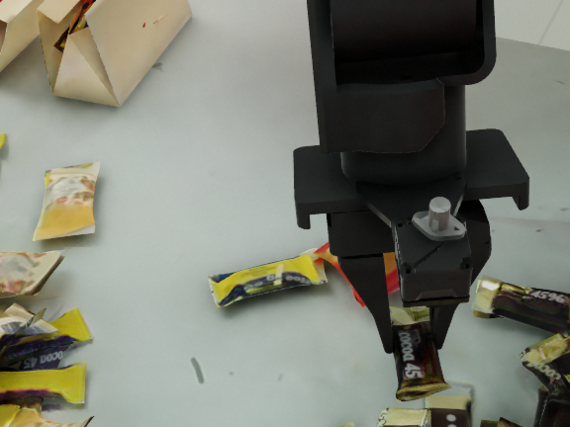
How far does the camera sit from the beige box at pixel <104, 74>?
[A] 26.9 inches
[B] 55.9 inches
[C] 242.8 inches
[D] 116.6 inches
A
How far away from the viewer does the point at <364, 9> sit?
[A] 14.1 inches
[B] 22.7 inches
A
Given the point at <177, 104> and the point at <374, 215>, return the one closer to the camera.
[A] the point at <374, 215>
[B] the point at <177, 104>
A
Checking: how far is the point at <302, 311> from my camera right now?
[A] 4.6 inches
[B] 9.8 inches
[C] 2.1 inches
[D] 21.0 inches
D
Work out which of the point at <44, 32> and the point at <90, 317> is closer to the camera.
[A] the point at <90, 317>
[B] the point at <44, 32>
A
distance camera the yellow cream packet at pixel <74, 197>
[A] 9.7 inches
[B] 23.8 inches
[C] 6.2 inches
[D] 15.2 inches
B
